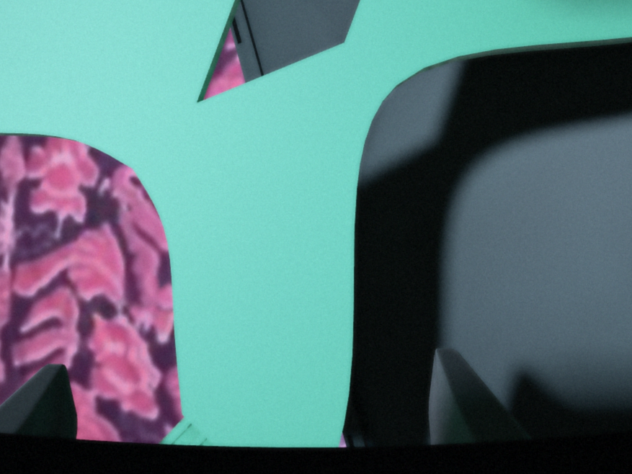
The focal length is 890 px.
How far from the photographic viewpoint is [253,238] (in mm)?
145

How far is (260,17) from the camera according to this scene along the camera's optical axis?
228mm

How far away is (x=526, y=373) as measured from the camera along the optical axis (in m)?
0.203

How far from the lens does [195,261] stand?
0.477 feet

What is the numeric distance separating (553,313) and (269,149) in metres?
0.088

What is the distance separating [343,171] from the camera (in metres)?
0.145

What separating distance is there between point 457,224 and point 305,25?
0.209ft

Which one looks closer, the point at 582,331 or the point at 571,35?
the point at 571,35

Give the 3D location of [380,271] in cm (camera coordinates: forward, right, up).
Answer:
(21.6, 1.6, -0.9)

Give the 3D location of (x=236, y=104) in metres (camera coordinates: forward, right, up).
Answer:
(0.145, -0.013, 0.022)

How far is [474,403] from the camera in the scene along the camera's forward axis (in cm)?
11.7

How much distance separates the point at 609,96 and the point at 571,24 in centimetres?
5.5

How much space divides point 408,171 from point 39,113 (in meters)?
0.096

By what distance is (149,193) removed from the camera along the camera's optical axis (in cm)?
14.5

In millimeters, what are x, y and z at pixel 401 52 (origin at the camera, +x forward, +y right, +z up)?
(145, 14, 30)

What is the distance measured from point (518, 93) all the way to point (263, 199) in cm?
8.4

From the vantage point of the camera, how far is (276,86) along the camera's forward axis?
0.145 meters

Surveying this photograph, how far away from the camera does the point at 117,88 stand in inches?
5.69

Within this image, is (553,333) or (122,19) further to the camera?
(553,333)

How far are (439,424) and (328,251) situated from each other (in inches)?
1.31

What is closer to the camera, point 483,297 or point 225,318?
point 225,318
